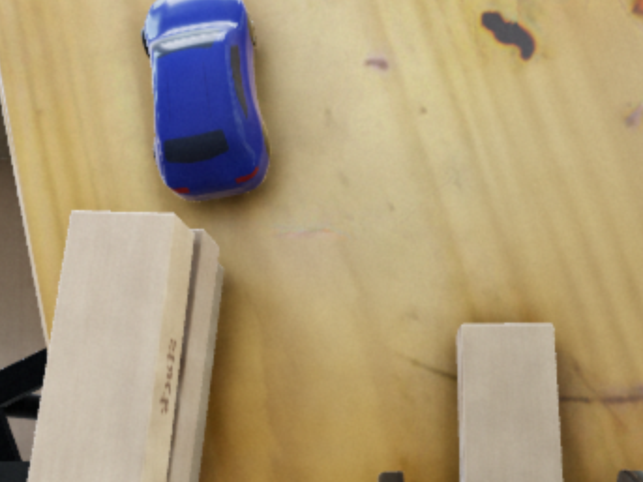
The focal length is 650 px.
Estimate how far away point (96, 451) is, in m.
0.140
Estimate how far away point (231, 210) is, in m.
0.200
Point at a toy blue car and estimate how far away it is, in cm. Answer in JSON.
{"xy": [197, 150], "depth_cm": 18.3}
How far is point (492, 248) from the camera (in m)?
0.195
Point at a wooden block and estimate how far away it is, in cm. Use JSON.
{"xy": [507, 475], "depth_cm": 16.5}
